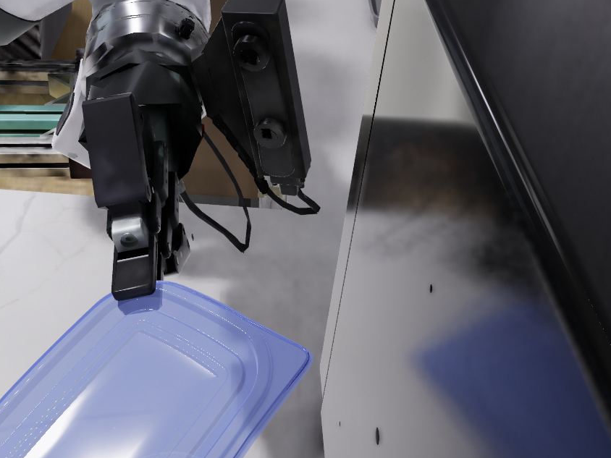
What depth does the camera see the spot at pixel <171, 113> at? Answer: ~483 millimeters
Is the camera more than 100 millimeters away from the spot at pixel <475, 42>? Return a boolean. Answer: true
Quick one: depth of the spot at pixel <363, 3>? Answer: ~1099 millimeters
